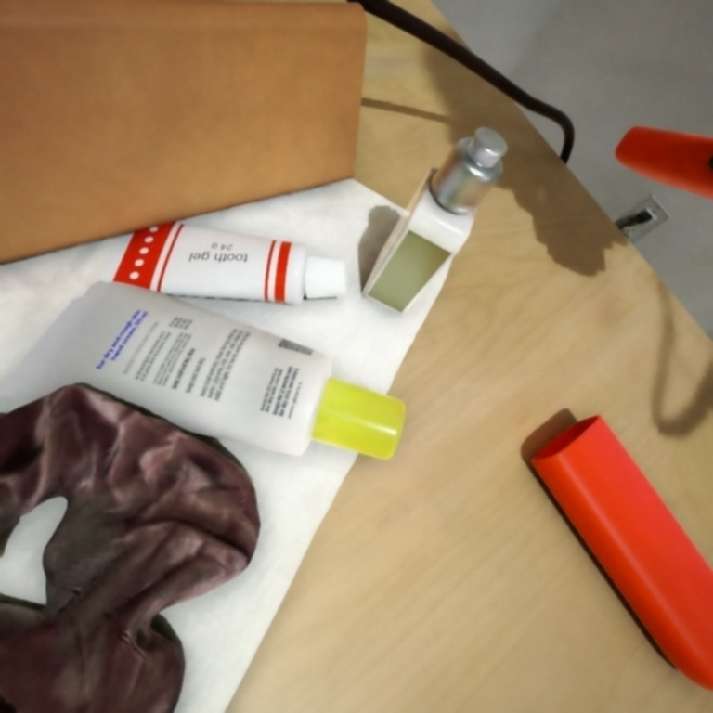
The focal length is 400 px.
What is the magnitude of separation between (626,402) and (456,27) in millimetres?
906

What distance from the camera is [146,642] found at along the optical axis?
0.10 meters

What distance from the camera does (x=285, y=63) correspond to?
152 mm

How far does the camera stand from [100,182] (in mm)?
138

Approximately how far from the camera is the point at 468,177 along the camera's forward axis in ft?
0.41

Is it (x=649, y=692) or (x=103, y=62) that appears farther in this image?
(x=649, y=692)

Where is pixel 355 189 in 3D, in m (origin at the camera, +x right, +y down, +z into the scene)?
(-0.001, -0.086, 0.206)

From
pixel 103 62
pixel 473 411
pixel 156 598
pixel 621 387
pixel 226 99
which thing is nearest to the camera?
pixel 156 598

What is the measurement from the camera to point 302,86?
16.1 cm

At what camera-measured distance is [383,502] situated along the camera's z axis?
0.15 m

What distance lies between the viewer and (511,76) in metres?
1.03

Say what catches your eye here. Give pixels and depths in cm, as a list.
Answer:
- white rectangular bottle (413,255): 14.9 cm

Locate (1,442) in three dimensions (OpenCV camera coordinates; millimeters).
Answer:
(-92, 22, 104)

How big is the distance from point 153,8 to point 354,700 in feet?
0.72

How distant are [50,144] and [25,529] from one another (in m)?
0.12

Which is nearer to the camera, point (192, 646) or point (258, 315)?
point (192, 646)

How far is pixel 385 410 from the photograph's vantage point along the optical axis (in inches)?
5.02

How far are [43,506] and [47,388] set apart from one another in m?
0.03
